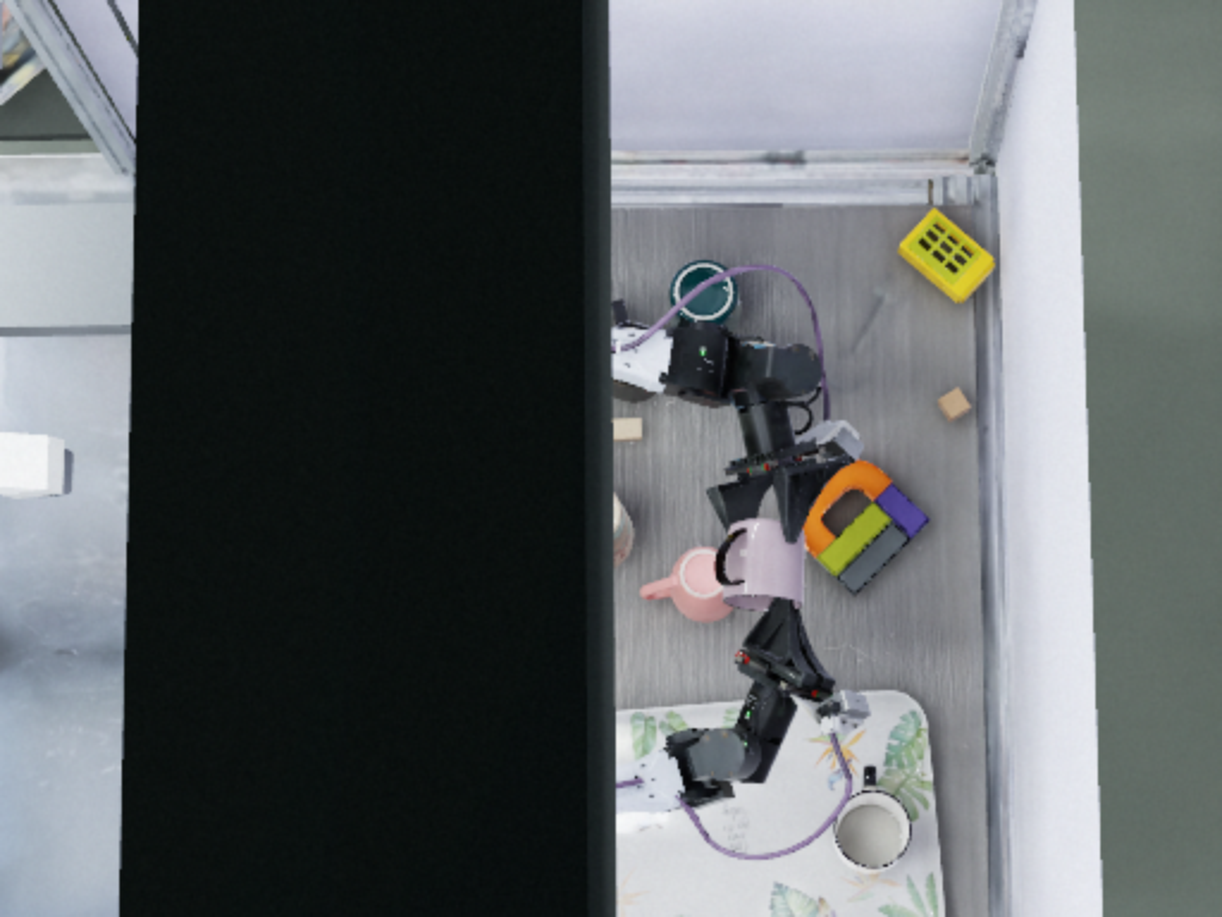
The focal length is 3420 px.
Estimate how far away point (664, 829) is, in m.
4.010
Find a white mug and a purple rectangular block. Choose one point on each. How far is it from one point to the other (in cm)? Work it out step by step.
White mug: at (877, 822), depth ≈ 399.3 cm
Purple rectangular block: at (898, 512), depth ≈ 406.1 cm
Offset across the image ≈ 36.3 cm
Depth offset = 406.1 - 399.3 = 6.8 cm
Total distance = sqrt(offset across the image^2 + depth offset^2) = sqrt(36.3^2 + 6.8^2) = 36.9 cm
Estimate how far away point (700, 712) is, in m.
4.031
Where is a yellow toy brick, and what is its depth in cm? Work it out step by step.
Pixel: (951, 285)
Edges: (914, 228), (979, 283)
Apparent size = sqrt((979 - 914)^2 + (283 - 228)^2) = 85 px
Real size ≈ 10.2 cm
Depth = focal length * real size / apparent size = 3420 * 10.2 / 85 = 410.4 cm
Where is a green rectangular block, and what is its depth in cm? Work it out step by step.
Pixel: (838, 548)
Edges: (825, 566), (881, 511)
Apparent size = sqrt((881 - 825)^2 + (566 - 511)^2) = 78 px
Real size ≈ 9.4 cm
Depth = focal length * real size / apparent size = 3420 * 9.4 / 78 = 412.2 cm
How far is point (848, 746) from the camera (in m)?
4.022
